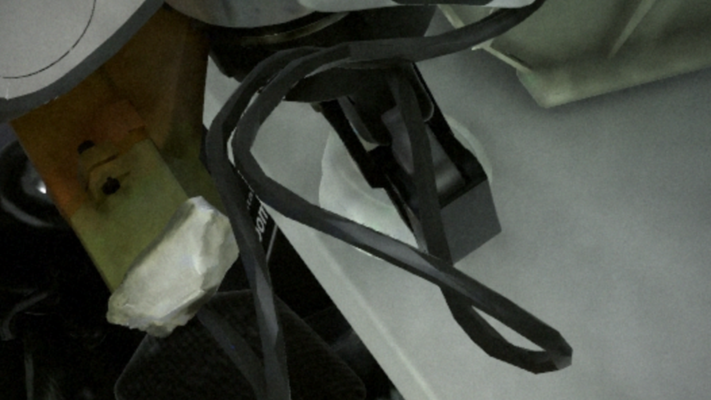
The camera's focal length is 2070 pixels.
1. How far is the spot at 37,243 from where the picture was taken? Roughly is fine. Tell me briefly.
Depth: 107 centimetres.
2. For this image, is the camera closer to the spot at 594,143 or not, when compared with the spot at 452,230? Answer yes or no.
no
3. Please determine how far apart the spot at 672,11 and the spot at 37,243 are. Roughly is fine. Tell me briefly.
Roughly 38 centimetres in a straight line.
4. Depth reading at the spot at 200,338? Roughly is fine. Tell me briefly.
Approximately 95 centimetres.
5. What distance separates the spot at 665,103 from the camera? Roughly is fine. Tell me briefly.
About 85 centimetres.
6. What depth does the camera see the spot at 634,131 at? Roughly is fine. Answer in a sentence.
That's 83 centimetres.
7. quick q: the spot at 672,11 under 200 centimetres from the cam? Answer yes or no.
yes
